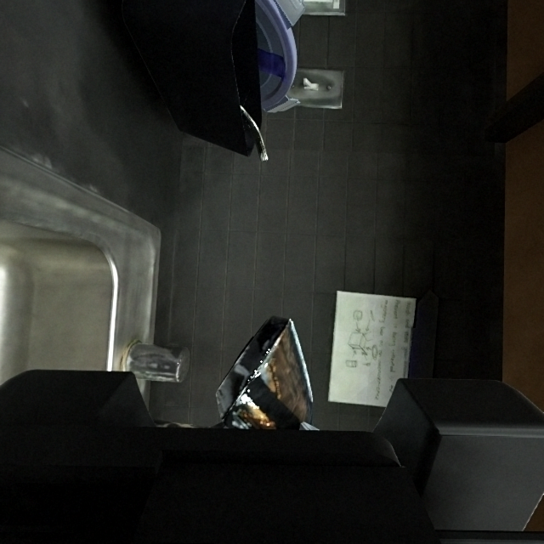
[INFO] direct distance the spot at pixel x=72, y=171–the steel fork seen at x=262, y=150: 6.9 inches
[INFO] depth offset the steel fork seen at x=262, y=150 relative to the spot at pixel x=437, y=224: -6.1 inches
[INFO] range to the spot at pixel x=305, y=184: 18.1 inches
